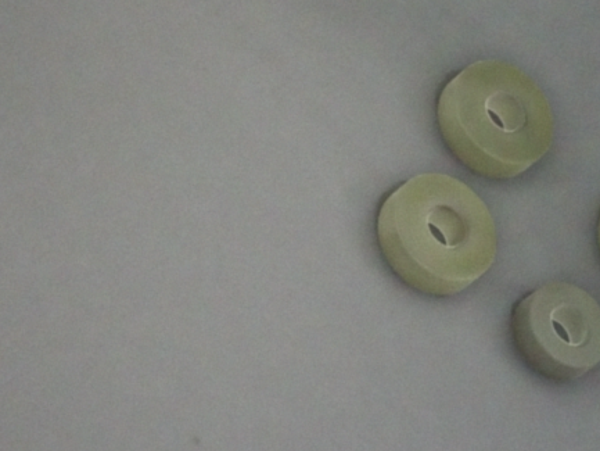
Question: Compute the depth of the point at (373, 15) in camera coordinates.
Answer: 2.21m

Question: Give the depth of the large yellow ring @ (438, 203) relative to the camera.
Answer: 2.15m

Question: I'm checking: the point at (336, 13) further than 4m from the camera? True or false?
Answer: false

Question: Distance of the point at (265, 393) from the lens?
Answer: 2.07m

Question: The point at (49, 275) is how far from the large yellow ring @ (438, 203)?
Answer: 0.22m

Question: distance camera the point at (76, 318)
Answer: 2.03m

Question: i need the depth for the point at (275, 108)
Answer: 2.15m

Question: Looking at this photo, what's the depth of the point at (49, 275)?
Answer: 2.04m

